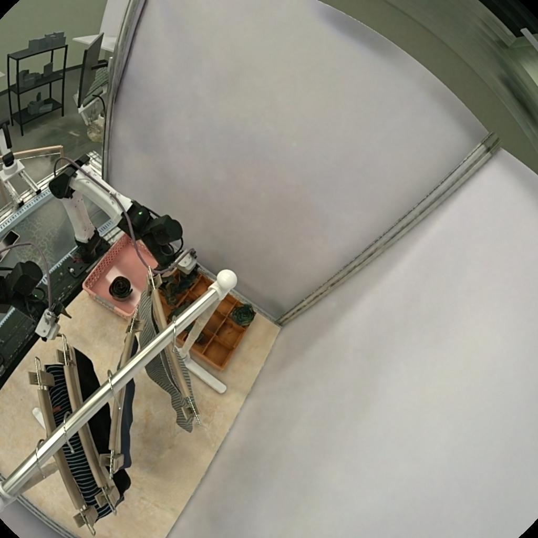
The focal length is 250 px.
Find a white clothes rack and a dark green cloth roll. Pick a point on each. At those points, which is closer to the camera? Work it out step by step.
White clothes rack: pixel (183, 319), depth ~ 32.8 cm
Dark green cloth roll: pixel (241, 312), depth ~ 90.3 cm
Compare the depths: 32.8 < 90.3
Closer to the camera: white clothes rack
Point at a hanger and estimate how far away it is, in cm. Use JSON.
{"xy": [113, 498], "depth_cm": 20.4}
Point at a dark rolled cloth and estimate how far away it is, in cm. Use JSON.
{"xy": [122, 288], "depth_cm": 74.1}
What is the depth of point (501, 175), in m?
0.302
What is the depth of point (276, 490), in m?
0.328
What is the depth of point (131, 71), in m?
0.565
